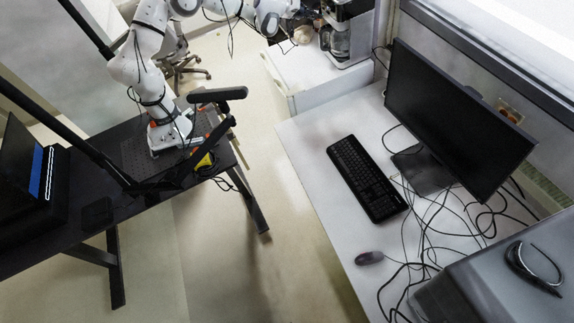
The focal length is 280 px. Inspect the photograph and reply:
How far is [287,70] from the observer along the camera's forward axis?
5.261 feet

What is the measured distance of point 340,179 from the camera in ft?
4.306

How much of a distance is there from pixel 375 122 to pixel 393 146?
167 millimetres

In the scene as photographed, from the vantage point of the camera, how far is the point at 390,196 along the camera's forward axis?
1.200m

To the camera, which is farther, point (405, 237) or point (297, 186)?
point (297, 186)

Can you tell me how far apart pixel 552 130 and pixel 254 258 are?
1.634m

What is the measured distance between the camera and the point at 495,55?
1.015m

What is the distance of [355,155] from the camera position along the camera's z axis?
4.404ft

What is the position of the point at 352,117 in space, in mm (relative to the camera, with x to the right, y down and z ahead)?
(346, -233, 1502)

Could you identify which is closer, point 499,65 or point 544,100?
point 544,100

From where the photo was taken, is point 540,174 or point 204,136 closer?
point 540,174

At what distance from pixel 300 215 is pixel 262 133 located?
0.852 metres

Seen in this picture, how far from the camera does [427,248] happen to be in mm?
1082

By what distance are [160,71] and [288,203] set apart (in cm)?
129.8

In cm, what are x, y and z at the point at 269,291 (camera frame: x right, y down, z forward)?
(-11.0, 80.9, 176.1)

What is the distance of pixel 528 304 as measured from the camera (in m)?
0.545

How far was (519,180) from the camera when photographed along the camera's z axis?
3.471ft
